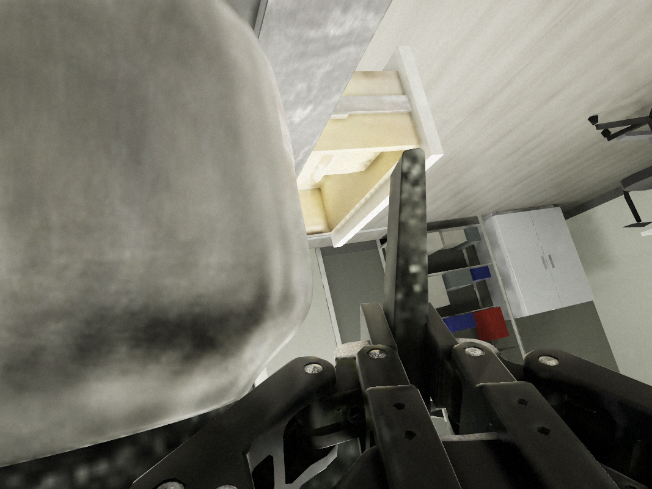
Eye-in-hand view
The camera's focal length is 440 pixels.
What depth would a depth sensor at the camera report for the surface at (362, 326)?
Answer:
roughly 160 millimetres
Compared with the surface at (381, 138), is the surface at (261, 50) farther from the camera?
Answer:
no
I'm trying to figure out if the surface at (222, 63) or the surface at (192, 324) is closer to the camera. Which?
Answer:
the surface at (192, 324)
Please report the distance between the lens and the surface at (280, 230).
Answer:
roughly 123 millimetres
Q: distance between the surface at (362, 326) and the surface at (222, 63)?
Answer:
roughly 99 millimetres
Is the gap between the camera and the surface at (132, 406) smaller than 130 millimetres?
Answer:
yes
